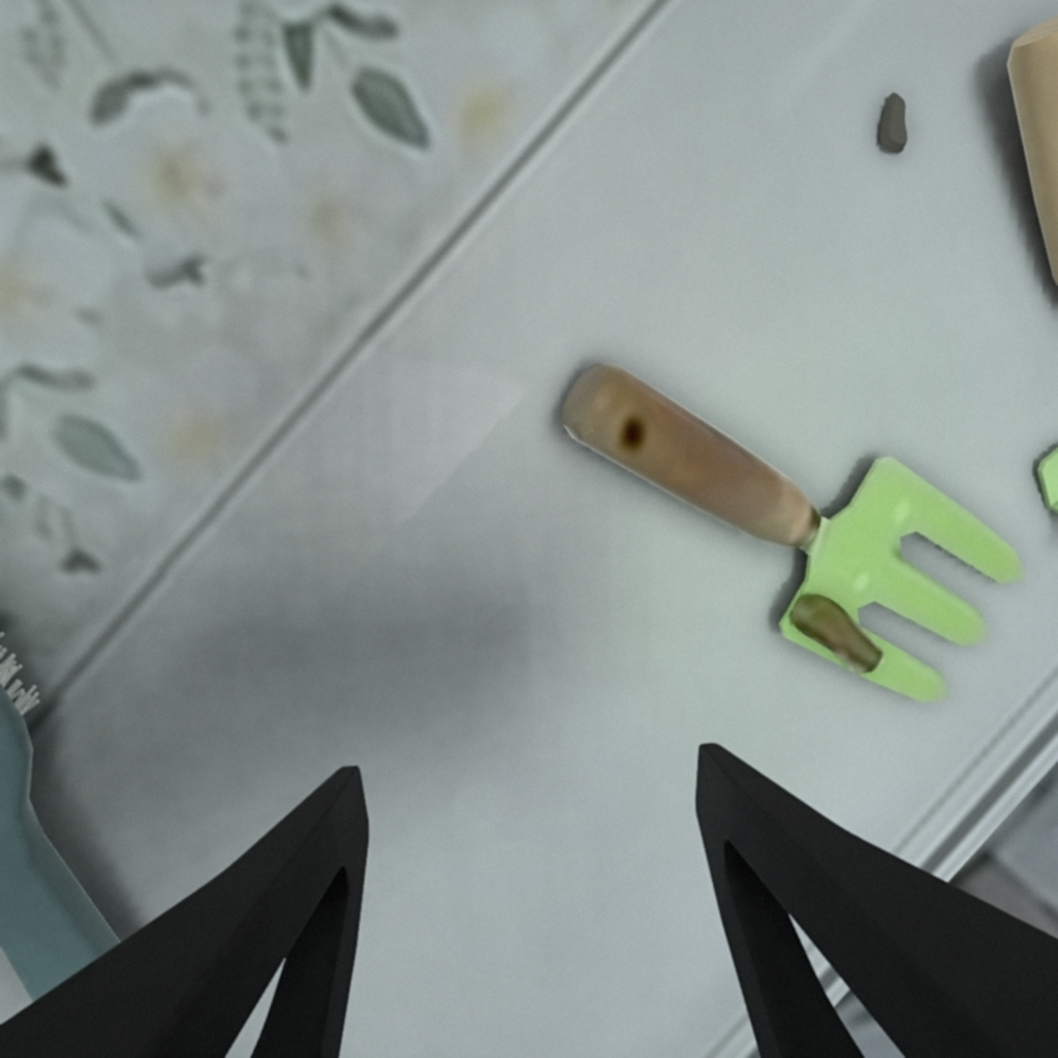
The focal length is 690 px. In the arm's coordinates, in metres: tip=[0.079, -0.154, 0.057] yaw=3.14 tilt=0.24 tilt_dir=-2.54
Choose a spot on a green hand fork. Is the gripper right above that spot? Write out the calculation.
Green hand fork: at (849, 561)
Going straight down, the gripper lands at: (458, 601)
Gap right in the image ≈ 0.124 m
Gap up in the image ≈ 0.000 m
Image right, in the arm's axes = (cos(yaw), sin(yaw)) = (cos(3.14), sin(3.14)) = (-1.000, 0.002)
Image up, in the arm's axes = (-sin(yaw), cos(yaw)) = (-0.002, -1.000)
Move = gap right × image right + gap up × image up = 0.124 × (-1.000, 0.002) + 0.000 × (-0.002, -1.000) = (-0.124, 0.000) m
Target = tip + move = (0.079, -0.154) + (-0.124, 0.000) = (-0.045, -0.154) m
Distance to move = √((-0.124)² + 0.000²) = 0.124 m
Lined up (within 0.02 m)? 0.124 ≥ 0.02, so no
